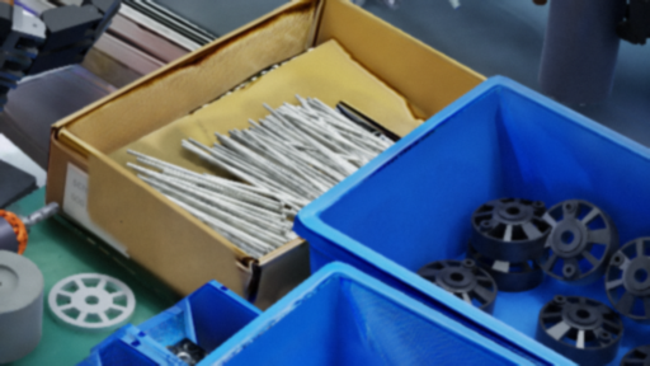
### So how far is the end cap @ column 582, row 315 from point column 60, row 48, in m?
about 0.52 m

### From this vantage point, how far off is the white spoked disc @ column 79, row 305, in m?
about 2.12 m

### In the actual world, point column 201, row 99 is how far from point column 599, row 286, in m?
about 0.41 m

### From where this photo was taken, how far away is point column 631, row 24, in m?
about 2.34 m

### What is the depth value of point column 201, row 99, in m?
about 2.32 m

